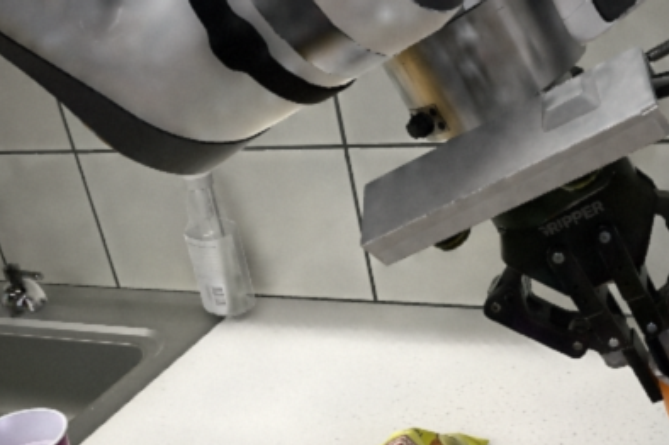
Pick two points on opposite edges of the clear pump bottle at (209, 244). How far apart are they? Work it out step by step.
Actual size ≈ 6.8 cm
Edges: (188, 250), (240, 237)
Size in the image = √((240 − 188)² + (250 − 237)²) = 54 px
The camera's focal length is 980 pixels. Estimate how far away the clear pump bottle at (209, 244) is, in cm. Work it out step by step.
Depth = focal length × actual size ÷ size in the image = 980 × 6.8 ÷ 54 = 123.4 cm
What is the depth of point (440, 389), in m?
1.015
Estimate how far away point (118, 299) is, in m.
1.334
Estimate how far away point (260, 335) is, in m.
1.186
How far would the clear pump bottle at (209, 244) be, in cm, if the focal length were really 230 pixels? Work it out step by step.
Depth = focal length × actual size ÷ size in the image = 230 × 6.8 ÷ 54 = 29.0 cm
